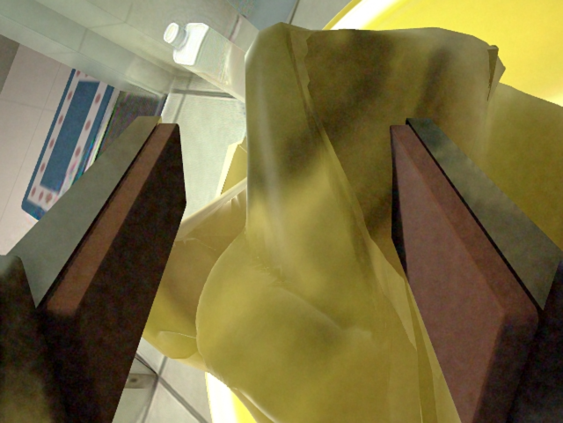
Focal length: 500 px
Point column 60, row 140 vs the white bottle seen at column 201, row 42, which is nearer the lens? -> the white bottle seen at column 201, row 42
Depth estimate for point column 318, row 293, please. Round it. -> 6 cm
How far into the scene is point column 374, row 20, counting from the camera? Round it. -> 24 cm
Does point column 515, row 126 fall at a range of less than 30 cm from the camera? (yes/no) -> yes
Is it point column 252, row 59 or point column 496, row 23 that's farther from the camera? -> point column 496, row 23
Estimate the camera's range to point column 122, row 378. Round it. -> 5 cm
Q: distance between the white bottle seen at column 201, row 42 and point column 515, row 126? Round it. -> 80 cm
